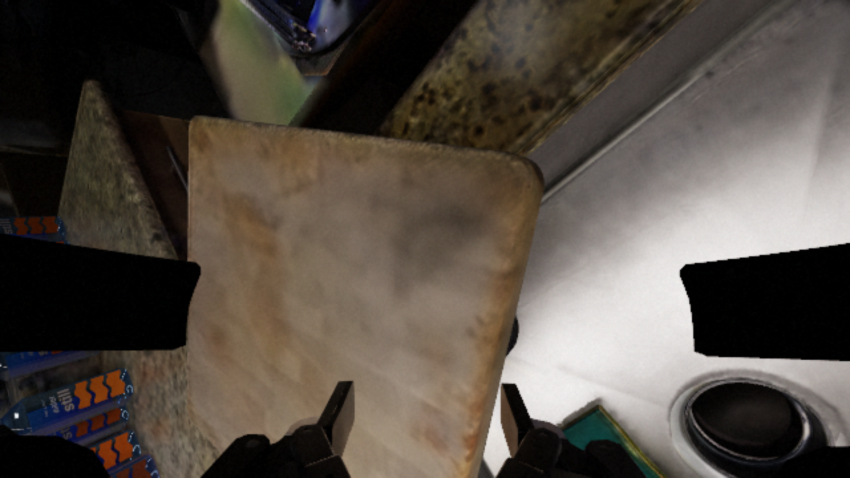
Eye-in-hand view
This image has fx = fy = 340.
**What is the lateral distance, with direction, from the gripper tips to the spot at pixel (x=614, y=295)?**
My estimate is 18.5 centimetres right.

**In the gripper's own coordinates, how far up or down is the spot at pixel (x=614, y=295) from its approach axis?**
Shift 1.3 centimetres up.

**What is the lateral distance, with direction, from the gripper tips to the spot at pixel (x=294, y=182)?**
My estimate is 10.7 centimetres left.

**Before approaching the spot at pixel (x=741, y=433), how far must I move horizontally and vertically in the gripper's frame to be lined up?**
You'd move 30.9 centimetres right and 12.2 centimetres down.

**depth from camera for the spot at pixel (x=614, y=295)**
Around 33.3 centimetres.

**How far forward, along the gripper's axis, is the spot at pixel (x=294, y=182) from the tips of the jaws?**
Around 10.8 centimetres forward.

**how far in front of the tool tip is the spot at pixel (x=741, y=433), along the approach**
14.3 centimetres.

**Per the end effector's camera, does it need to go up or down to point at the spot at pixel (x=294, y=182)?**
Nudge it up.

